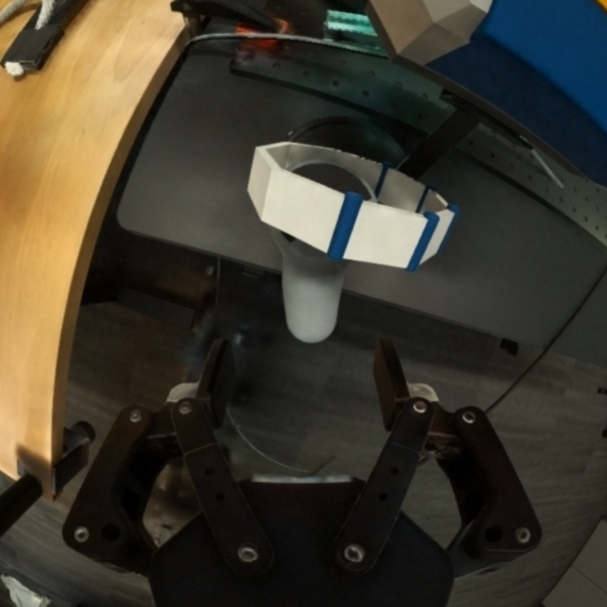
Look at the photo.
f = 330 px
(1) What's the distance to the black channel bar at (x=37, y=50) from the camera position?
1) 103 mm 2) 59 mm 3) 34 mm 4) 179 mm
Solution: 4) 179 mm
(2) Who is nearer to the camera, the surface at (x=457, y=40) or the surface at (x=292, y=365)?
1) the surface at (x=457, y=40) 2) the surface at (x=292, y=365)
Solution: 1) the surface at (x=457, y=40)
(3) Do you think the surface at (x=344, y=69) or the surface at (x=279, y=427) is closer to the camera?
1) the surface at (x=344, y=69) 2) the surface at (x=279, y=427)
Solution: 1) the surface at (x=344, y=69)
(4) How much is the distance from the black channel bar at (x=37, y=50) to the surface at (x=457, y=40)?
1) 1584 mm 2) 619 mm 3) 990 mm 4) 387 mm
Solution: 4) 387 mm
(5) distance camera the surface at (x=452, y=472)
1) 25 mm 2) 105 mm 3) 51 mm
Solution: 2) 105 mm
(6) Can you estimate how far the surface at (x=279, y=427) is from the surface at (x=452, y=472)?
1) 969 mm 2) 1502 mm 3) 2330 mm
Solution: 1) 969 mm
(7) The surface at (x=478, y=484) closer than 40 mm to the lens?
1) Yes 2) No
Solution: 2) No
